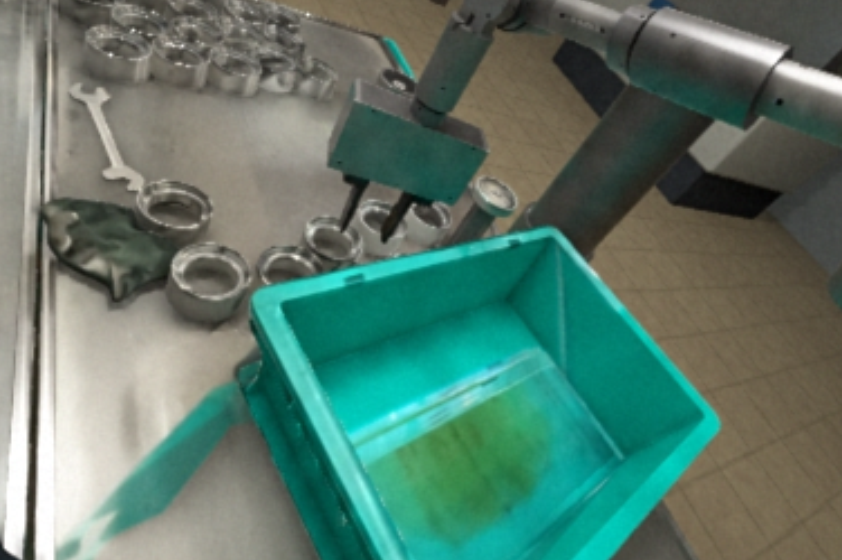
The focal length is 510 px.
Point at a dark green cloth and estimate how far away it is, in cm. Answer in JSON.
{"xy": [124, 254], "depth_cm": 49.6}
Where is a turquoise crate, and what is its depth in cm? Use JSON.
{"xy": [478, 458], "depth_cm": 55.5}
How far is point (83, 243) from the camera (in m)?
0.482
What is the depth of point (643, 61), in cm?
38.0
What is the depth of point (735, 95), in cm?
34.5
